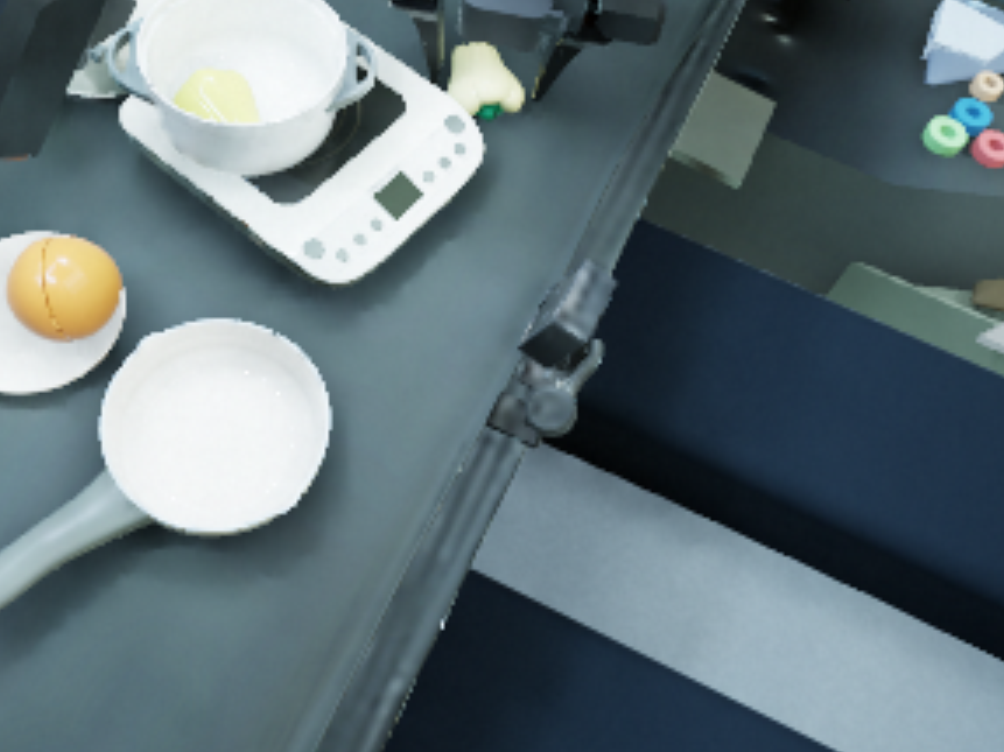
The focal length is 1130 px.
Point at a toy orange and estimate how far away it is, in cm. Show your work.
Pixel: (75, 285)
Opposite edges: (65, 234), (98, 331)
Size in pixels = sqrt((98 - 65)^2 + (331 - 234)^2) = 102 px
Physical size ≈ 5.4 cm
Distance from the camera = focal length * physical size / size in pixels = 1130 * 5.4 / 102 = 59.8 cm
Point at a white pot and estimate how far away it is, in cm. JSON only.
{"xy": [173, 43], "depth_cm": 66.9}
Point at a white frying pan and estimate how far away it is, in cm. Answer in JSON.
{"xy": [176, 445], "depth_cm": 59.9}
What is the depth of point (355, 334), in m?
0.647
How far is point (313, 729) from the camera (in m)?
0.533
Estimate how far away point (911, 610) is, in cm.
81.3
